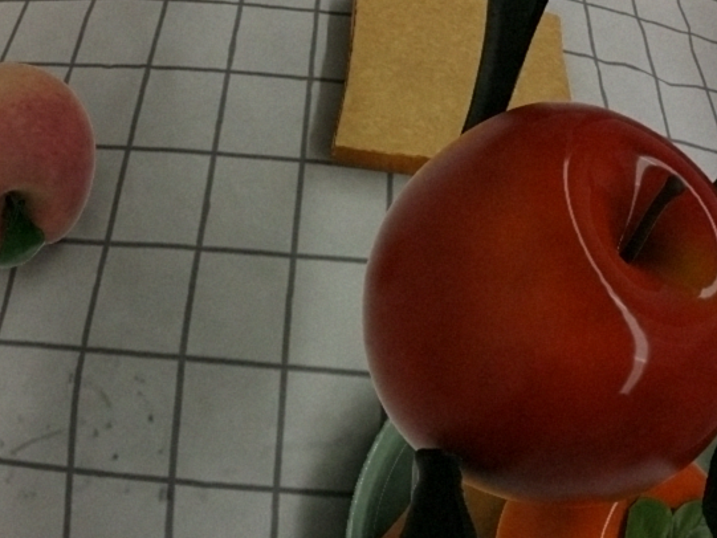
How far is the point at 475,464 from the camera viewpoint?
105 mm

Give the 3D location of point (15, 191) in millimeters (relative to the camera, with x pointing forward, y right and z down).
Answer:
(216, -125, -30)

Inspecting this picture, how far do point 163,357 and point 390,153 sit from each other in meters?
0.125

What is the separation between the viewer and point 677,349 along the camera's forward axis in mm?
91

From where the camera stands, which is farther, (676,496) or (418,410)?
(676,496)

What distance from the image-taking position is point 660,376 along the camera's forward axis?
0.090 m

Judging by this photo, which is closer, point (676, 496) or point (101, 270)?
point (676, 496)

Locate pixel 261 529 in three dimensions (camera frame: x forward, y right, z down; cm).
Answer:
(22.6, -3.6, 9.5)

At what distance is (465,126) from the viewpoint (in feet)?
0.463

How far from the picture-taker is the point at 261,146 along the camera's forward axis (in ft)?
0.945

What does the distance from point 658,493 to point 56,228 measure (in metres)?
0.225

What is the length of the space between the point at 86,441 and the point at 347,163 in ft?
0.523

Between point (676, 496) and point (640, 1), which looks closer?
point (676, 496)

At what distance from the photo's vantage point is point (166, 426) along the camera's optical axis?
232 millimetres

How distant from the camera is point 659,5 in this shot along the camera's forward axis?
378mm

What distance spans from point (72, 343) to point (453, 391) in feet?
0.611

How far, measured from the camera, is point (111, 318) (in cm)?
24.3
